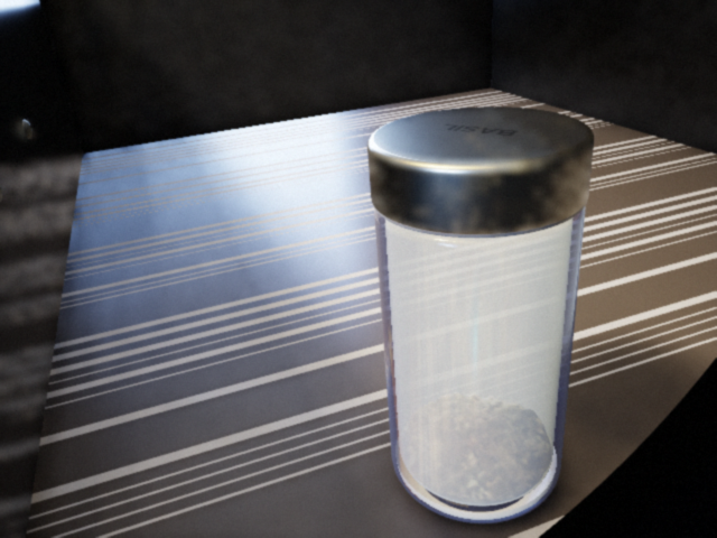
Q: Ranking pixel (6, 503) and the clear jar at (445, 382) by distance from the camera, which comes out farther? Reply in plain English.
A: Ranking pixel (6, 503) and the clear jar at (445, 382) by depth, the farther comes out as pixel (6, 503).
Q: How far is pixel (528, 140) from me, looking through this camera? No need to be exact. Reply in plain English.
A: In this image, the depth of pixel (528, 140) is roughly 12 cm.
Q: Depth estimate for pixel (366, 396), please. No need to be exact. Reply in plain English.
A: Pixel (366, 396) is at a depth of 20 cm.
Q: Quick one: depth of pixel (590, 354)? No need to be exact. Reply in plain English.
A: Pixel (590, 354) lies at roughly 21 cm from the camera.
